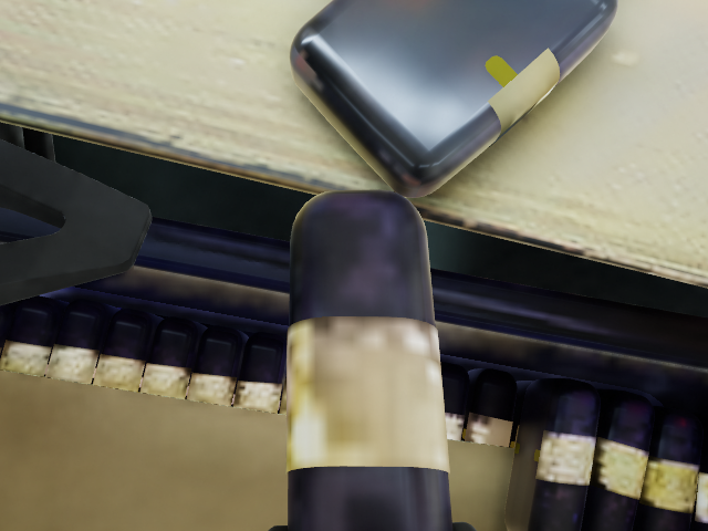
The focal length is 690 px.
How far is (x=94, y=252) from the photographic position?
0.412 ft

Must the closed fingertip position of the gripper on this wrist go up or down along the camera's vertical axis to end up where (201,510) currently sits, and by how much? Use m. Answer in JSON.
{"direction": "down", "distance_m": 0.087}

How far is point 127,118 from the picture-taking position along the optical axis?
208mm

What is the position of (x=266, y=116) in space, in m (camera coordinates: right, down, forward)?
(-0.027, -0.045, 0.210)

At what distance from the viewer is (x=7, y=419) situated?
37.9cm

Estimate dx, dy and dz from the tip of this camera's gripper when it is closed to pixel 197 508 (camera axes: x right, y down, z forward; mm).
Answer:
(-88, 86, 266)

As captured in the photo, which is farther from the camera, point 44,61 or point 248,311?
point 248,311

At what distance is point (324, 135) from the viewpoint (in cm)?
20.9

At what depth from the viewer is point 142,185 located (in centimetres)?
96.4

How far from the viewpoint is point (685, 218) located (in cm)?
20.8

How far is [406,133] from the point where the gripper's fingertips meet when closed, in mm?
111

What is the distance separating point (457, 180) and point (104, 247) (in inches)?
4.51

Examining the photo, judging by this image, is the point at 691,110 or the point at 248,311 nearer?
the point at 691,110

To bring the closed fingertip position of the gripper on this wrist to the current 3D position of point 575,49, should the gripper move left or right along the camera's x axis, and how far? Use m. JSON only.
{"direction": "right", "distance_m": 0.059}

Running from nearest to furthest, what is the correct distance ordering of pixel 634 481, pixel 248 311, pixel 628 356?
pixel 628 356
pixel 634 481
pixel 248 311

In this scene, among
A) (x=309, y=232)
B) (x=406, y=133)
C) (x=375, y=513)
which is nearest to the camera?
(x=375, y=513)

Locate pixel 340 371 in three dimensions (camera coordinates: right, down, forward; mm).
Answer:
(-2, 16, 106)

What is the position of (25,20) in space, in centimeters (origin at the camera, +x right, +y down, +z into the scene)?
(-10.1, -7.5, 21.2)

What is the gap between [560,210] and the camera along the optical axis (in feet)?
0.681

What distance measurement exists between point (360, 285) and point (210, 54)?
0.423 ft

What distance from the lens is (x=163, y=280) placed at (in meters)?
0.292

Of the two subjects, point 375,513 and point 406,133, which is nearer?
point 375,513

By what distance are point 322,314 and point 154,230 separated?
0.163 metres

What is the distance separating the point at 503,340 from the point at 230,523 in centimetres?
19.2

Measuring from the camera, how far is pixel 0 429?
37.8 cm

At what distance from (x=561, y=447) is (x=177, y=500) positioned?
205mm
